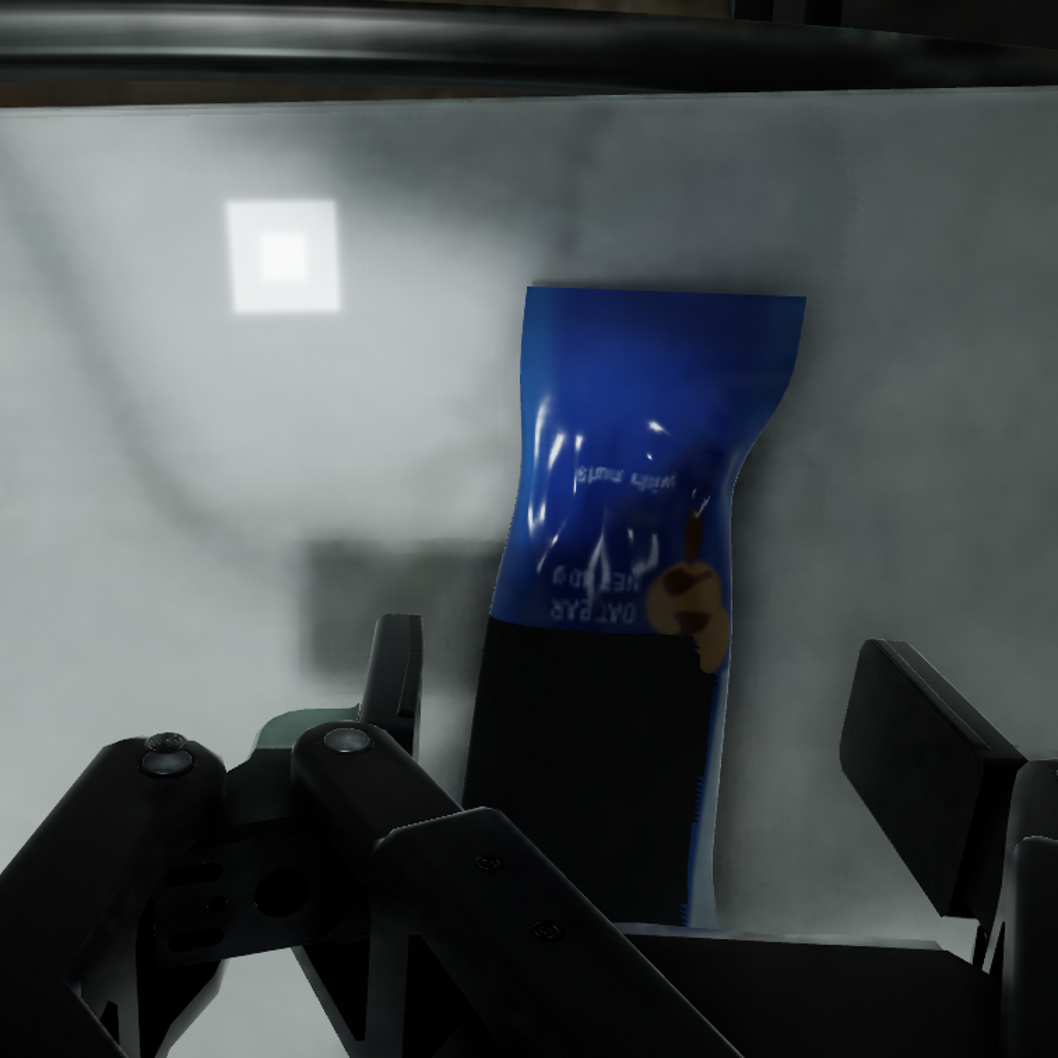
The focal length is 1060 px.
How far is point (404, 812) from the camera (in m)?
0.101
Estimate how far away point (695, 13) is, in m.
0.988
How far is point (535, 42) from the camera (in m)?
0.257
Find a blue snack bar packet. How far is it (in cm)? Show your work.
Location: (617, 510)
Edge pixels: (496, 582), (732, 612)
Apparent size = sqrt((732 - 496)^2 + (612 - 582)^2) = 238 px
Real size ≈ 4.0 cm
Depth = focal length * real size / apparent size = 1060 * 4.0 / 238 = 17.8 cm
